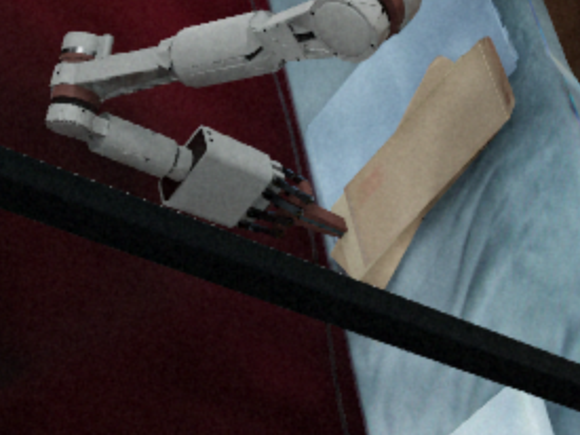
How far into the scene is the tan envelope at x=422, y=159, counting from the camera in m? 1.60 m
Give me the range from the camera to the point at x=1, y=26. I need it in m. 2.19 m
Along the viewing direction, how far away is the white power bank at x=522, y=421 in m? 1.33 m
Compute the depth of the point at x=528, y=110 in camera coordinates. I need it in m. 1.51 m
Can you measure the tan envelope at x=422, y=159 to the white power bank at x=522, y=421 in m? 0.36 m
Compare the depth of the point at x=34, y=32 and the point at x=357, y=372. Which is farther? the point at x=34, y=32
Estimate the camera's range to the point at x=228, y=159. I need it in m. 1.56 m
